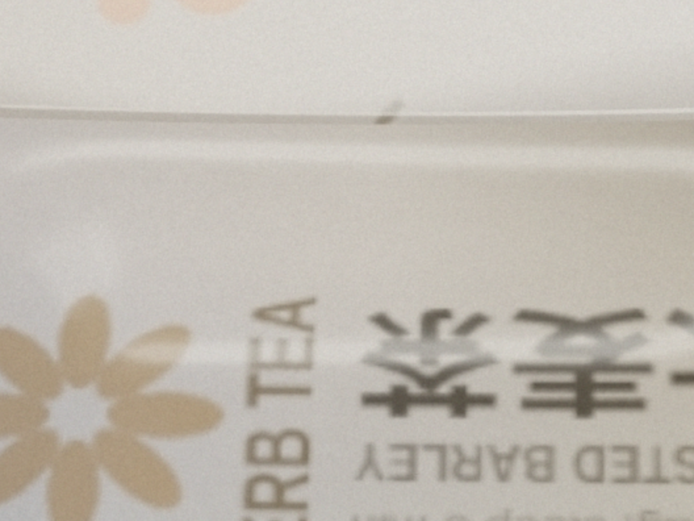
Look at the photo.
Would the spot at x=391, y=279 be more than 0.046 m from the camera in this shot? yes
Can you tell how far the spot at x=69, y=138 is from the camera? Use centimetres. roughly 11.7 cm
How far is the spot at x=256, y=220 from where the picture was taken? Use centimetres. roughly 11.3 cm
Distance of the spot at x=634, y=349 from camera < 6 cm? no
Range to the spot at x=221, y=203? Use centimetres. roughly 11.4 cm
